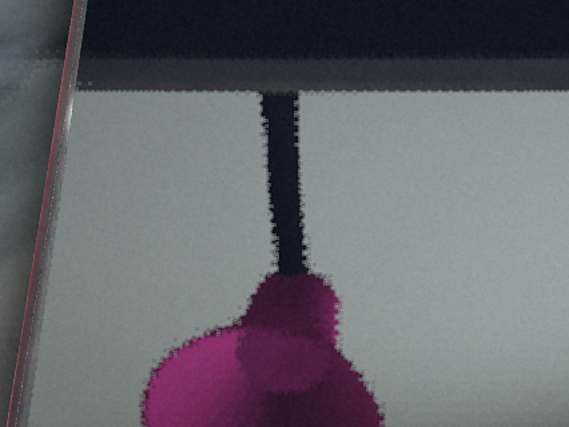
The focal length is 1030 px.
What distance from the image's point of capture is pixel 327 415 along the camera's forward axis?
10.7cm

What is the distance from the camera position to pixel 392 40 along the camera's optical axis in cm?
12.2

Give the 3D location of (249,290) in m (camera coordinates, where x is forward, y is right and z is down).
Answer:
(0.112, -0.004, 0.008)

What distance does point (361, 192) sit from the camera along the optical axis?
0.378 ft

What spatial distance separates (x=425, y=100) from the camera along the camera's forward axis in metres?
0.119

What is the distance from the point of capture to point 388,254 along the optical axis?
0.369ft

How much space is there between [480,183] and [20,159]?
6.0 centimetres

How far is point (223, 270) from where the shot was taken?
0.113 m

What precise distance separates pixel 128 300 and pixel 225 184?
17 millimetres

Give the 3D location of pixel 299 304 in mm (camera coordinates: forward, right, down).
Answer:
(111, 2, 10)

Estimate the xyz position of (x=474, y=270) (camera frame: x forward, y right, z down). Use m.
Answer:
(0.111, 0.021, 0.006)

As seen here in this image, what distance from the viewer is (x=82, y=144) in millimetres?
120

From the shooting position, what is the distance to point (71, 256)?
4.54 inches

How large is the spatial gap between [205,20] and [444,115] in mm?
31

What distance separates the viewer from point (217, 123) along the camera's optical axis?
0.393ft

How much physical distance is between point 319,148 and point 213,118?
0.51 inches
